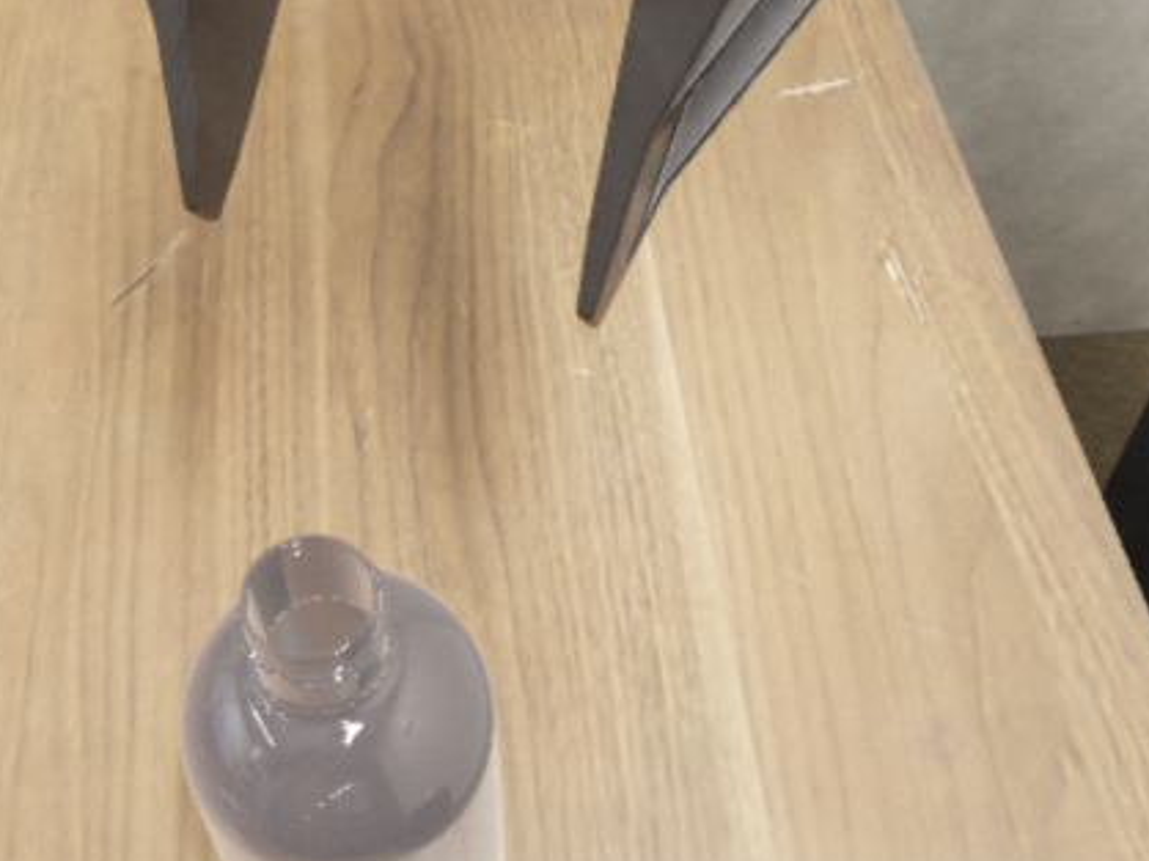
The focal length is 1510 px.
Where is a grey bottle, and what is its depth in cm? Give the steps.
Pixel: (386, 785)
Edges: (193, 790), (497, 743)
Apparent span = sqrt((497 - 193)**2 + (790 - 743)**2) = 308 px
True span ~ 5.8 cm
Depth = focal length * true span / apparent span = 1510 * 5.8 / 308 = 28.4 cm
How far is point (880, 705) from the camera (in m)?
0.384
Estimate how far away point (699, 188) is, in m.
0.509
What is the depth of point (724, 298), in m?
0.477
